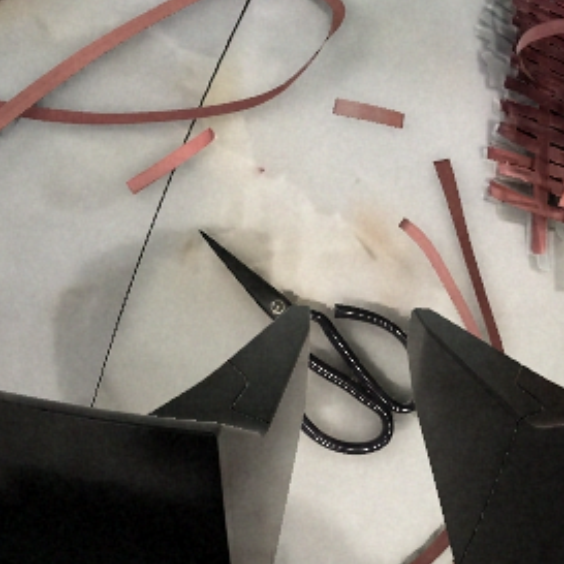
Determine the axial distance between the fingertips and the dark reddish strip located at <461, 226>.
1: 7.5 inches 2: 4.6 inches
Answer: 1
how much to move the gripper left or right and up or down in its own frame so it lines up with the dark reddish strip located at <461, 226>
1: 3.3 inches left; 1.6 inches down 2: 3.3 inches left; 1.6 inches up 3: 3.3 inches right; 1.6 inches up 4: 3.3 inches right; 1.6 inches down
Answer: 4
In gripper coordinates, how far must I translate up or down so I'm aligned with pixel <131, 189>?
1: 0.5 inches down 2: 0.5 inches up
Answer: 1
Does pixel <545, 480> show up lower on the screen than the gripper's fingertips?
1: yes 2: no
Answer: 1
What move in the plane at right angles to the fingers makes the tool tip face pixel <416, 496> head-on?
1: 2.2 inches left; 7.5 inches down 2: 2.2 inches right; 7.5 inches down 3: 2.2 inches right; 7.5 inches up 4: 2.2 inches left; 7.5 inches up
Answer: 2
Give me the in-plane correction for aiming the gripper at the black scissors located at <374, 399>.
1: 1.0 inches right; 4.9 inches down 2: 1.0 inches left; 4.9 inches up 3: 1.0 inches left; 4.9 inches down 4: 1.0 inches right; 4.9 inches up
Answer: 1
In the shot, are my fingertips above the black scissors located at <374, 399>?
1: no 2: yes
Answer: 2
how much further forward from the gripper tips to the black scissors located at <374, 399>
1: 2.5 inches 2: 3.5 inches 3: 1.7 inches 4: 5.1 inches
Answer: 4
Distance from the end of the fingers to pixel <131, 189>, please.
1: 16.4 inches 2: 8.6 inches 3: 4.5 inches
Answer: 2
